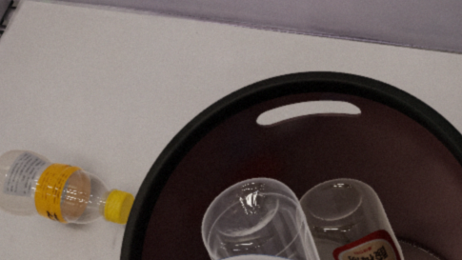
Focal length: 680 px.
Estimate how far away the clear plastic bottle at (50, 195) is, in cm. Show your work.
Physical size ~ 5.5 cm
Edge pixels: (45, 217), (58, 162)
Size in the image = sqrt((58 - 45)**2 + (217 - 162)**2) = 57 px
Distance from the camera = focal length * physical size / size in the image = 680 * 5.5 / 57 = 65.6 cm
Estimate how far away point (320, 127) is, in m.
0.429
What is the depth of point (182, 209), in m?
0.423
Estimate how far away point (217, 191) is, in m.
0.446
